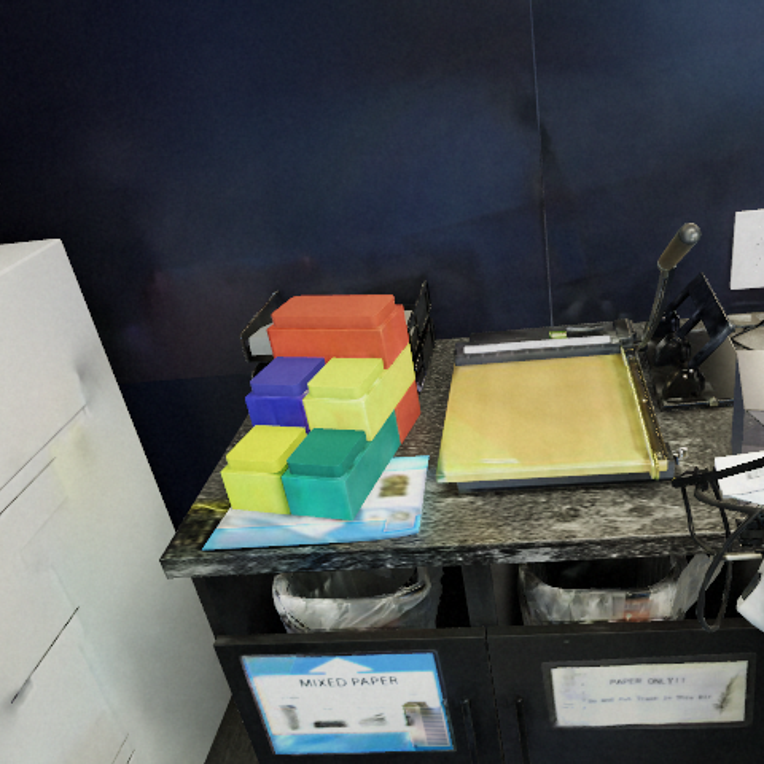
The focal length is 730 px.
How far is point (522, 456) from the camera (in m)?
1.000
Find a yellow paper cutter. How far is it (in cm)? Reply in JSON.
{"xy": [497, 403], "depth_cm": 113.3}
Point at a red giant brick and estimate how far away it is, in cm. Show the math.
Position in the image: (315, 336)
Endpoints: (267, 331), (407, 331)
Span in the image = 407 - 267 = 140 px
Actual span ~ 21.7 cm
Depth = focal length * actual span / span in the image = 730 * 21.7 / 140 = 113.2 cm
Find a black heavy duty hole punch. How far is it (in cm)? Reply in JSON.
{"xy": [689, 379], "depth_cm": 112.5}
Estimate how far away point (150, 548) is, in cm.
149.2
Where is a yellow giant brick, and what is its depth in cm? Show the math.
Position in the image: (266, 462)
Endpoints: (252, 510), (269, 426)
Span in the image = sqrt((269 - 252)**2 + (510 - 426)**2) = 86 px
Actual span ~ 12.5 cm
Depth = focal length * actual span / span in the image = 730 * 12.5 / 86 = 106.1 cm
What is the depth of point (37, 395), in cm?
119.4
